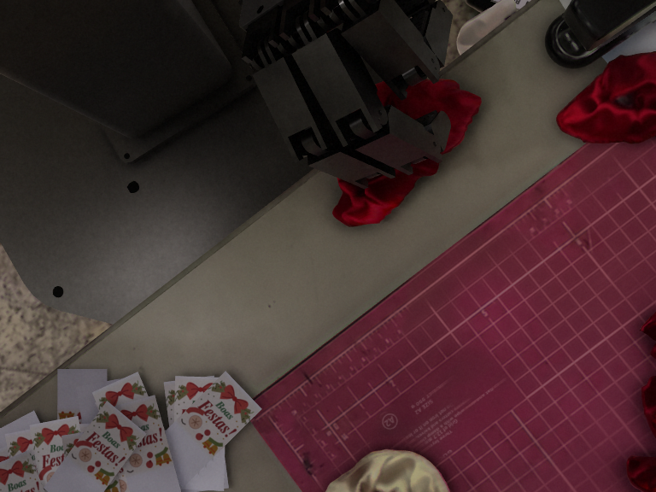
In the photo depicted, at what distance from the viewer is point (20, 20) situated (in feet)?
1.671

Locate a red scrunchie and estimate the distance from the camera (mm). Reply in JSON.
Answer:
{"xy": [631, 99], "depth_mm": 486}

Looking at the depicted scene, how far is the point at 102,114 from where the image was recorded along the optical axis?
725mm

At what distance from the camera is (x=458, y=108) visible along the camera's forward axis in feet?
1.583

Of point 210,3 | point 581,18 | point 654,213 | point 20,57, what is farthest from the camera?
point 210,3

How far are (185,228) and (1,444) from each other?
36.1 cm

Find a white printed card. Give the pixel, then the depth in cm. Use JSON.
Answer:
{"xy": [103, 448], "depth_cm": 51.2}

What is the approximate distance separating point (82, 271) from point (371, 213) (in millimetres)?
471

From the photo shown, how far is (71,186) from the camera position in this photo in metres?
0.857

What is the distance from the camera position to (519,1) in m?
1.168

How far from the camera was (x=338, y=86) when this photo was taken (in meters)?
0.401

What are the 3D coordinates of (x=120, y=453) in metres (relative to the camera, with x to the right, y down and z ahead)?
(-0.139, 0.138, 0.510)

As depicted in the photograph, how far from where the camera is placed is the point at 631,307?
0.489 m

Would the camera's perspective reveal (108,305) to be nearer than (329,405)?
No

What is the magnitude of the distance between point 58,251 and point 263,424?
0.447 metres

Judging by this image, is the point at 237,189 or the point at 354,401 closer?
the point at 354,401

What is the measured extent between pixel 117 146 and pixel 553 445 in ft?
1.857

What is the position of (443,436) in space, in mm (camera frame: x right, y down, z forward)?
(75, 124, 498)

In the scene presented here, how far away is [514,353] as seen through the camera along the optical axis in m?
0.495
